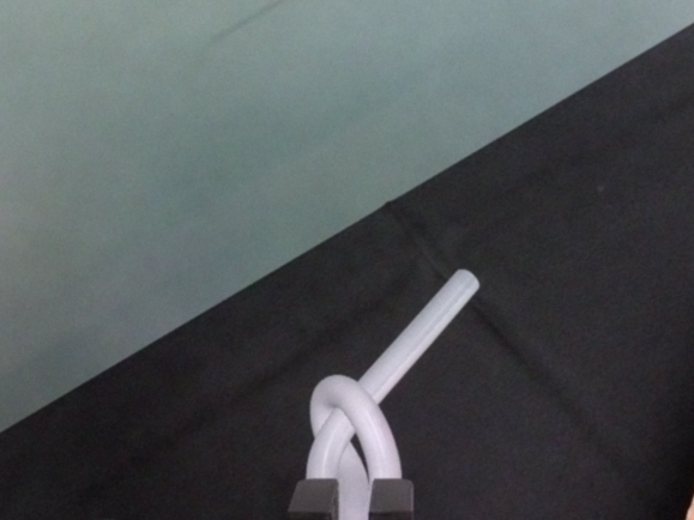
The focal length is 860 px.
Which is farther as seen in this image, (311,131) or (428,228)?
(311,131)

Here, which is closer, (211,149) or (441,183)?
(441,183)

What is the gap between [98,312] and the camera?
0.718 m

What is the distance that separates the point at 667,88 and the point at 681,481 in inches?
7.31

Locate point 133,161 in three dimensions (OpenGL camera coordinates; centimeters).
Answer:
(-15.8, 7.3, -65.1)

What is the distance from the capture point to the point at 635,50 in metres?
0.799

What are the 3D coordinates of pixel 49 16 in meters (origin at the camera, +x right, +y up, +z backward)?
(-0.190, 0.156, -0.566)

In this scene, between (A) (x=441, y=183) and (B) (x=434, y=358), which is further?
(A) (x=441, y=183)

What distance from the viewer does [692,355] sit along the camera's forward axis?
0.281 metres

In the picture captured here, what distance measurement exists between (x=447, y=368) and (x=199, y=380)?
0.335 feet

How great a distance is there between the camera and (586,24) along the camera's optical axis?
755mm

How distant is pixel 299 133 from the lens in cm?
69.7

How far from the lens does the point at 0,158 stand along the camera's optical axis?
60.8 cm

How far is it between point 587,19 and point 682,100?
0.424 metres

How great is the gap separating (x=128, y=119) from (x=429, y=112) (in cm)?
25.4

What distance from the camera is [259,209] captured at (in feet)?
2.377

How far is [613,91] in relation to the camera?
1.243ft
